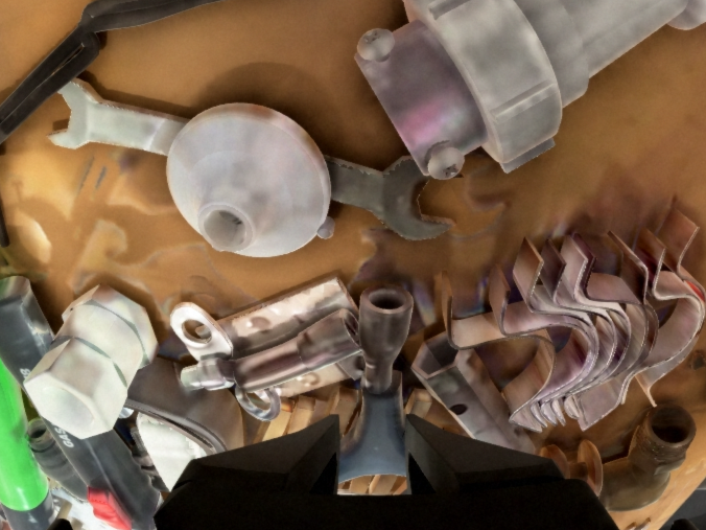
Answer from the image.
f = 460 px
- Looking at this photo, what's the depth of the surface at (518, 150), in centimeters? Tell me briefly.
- About 7.8 centimetres.
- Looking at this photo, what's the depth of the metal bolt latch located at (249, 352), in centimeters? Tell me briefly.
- About 14.9 centimetres.
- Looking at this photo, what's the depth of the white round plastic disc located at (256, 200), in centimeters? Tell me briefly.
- About 10.1 centimetres.
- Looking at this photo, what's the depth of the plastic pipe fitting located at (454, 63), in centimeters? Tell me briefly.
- About 7.0 centimetres.
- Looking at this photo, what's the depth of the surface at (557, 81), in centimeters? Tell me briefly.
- About 7.0 centimetres.
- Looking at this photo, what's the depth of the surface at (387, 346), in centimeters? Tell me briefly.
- About 12.5 centimetres.
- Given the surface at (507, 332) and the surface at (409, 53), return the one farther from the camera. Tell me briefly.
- Looks like the surface at (507, 332).
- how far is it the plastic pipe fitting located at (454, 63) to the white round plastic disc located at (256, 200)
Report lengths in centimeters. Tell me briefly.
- Somewhere around 5.3 centimetres.
